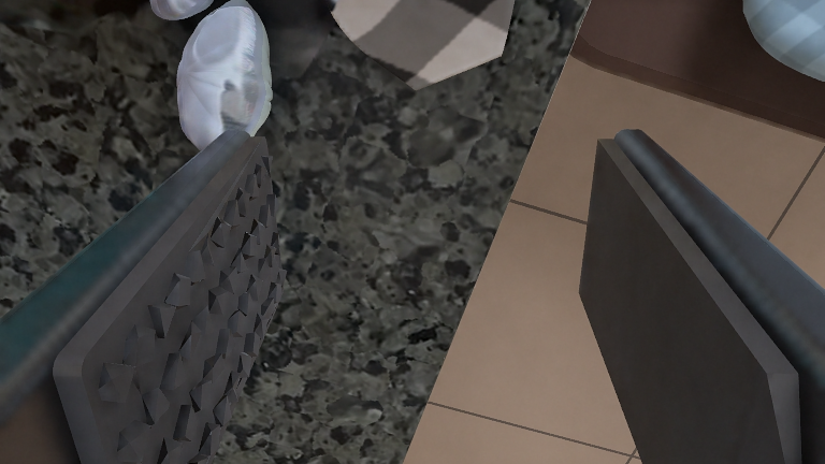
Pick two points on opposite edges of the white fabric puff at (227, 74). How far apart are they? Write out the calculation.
Real size ≈ 2.5 cm
Opposite edges: (177, 78), (270, 71)
Size in pixels = sqrt((270 - 177)^2 + (78 - 71)^2) = 93 px
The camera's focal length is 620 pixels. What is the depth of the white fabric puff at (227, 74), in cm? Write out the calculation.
Distance from the camera = focal length * real size / size in pixels = 620 * 2.5 / 93 = 16.7 cm
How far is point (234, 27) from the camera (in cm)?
16.5
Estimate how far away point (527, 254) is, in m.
1.071
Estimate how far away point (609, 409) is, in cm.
121.3
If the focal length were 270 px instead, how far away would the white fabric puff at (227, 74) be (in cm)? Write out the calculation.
Distance from the camera = focal length * real size / size in pixels = 270 * 2.5 / 93 = 7.3 cm
